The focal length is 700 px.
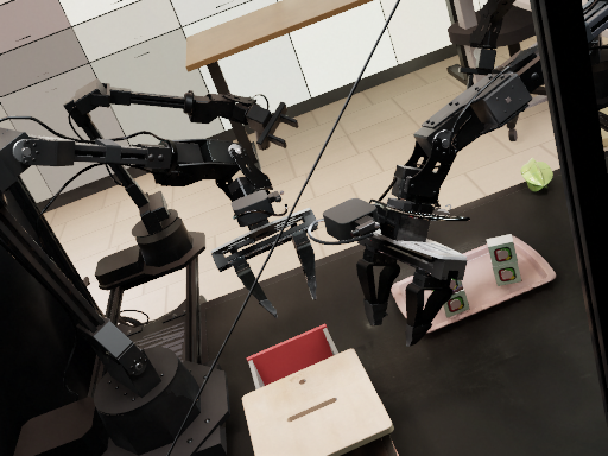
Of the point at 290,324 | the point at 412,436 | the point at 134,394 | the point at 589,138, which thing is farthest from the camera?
the point at 290,324

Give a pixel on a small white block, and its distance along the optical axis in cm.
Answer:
[504,257], 100.8 cm

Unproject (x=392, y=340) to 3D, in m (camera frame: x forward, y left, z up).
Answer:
(1.021, -0.129, -0.163)

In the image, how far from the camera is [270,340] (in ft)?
3.69

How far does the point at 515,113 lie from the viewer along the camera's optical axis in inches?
29.03

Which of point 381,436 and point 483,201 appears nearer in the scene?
point 381,436

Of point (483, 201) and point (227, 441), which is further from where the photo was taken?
point (483, 201)

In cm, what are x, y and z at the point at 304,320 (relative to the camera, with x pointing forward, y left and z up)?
(113.9, -0.1, -14.9)

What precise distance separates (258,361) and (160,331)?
0.38 metres

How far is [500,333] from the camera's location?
95.7 centimetres

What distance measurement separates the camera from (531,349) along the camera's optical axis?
91.1 centimetres

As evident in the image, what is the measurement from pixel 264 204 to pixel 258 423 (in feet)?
0.85

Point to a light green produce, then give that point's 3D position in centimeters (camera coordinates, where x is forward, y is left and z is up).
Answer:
(534, 181), at (121.5, -39.9, 8.1)

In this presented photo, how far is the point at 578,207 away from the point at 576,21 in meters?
0.11

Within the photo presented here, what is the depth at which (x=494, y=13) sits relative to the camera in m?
1.42

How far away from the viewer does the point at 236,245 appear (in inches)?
36.72

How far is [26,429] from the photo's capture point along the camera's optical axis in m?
0.99

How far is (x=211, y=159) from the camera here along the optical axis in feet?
3.08

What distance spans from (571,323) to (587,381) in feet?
0.36
